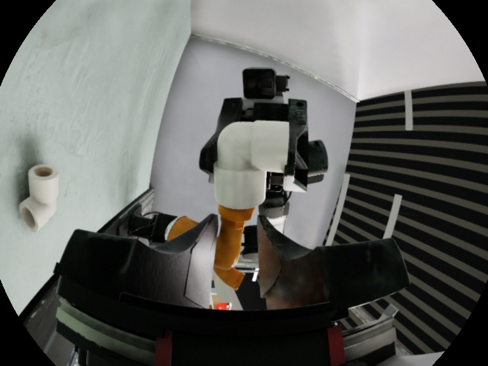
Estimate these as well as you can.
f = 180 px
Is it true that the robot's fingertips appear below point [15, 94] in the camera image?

Yes.

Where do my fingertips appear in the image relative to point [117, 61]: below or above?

Below.

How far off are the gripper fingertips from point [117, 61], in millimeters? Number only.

314

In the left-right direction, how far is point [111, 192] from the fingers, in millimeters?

281 to the left

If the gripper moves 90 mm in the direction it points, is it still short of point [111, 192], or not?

Yes.

